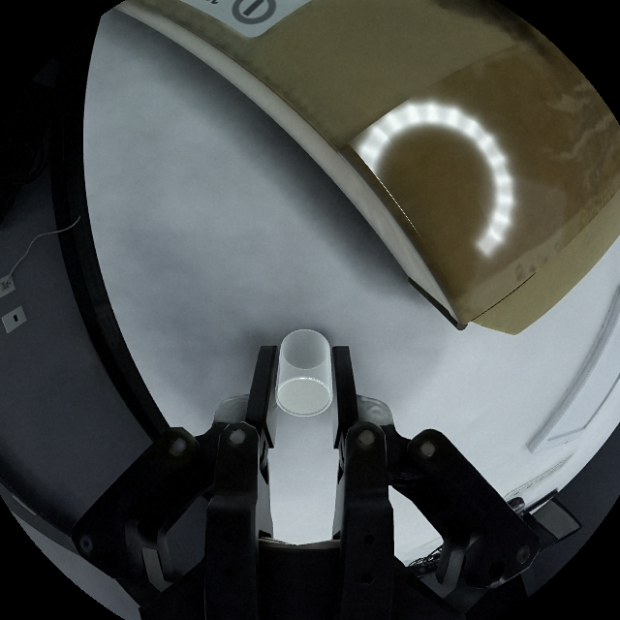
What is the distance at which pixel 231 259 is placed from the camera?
4.01 inches

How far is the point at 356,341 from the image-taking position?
0.389ft

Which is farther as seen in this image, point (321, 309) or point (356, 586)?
point (321, 309)

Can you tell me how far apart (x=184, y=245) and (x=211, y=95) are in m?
0.07

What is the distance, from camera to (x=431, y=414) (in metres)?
0.14

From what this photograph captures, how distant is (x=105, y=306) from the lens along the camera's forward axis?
0.89 metres

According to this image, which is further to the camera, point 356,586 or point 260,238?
point 260,238

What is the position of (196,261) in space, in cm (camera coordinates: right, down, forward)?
(-5.1, -2.2, 10.2)

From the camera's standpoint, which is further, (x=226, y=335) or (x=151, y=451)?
(x=226, y=335)

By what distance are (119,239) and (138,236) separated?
13 millimetres

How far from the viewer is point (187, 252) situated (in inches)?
3.94

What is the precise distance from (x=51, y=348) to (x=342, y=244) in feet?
3.95

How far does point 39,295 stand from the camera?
0.56m

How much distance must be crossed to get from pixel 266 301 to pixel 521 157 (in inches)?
4.22

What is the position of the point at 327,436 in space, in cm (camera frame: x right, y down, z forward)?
(1.2, 8.3, 14.9)

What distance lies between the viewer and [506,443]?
17.4 cm

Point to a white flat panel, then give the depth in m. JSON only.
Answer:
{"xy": [558, 424], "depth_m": 0.155}

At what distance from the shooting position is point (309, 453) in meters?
0.16

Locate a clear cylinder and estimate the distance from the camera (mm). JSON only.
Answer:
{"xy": [311, 391], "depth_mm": 88}
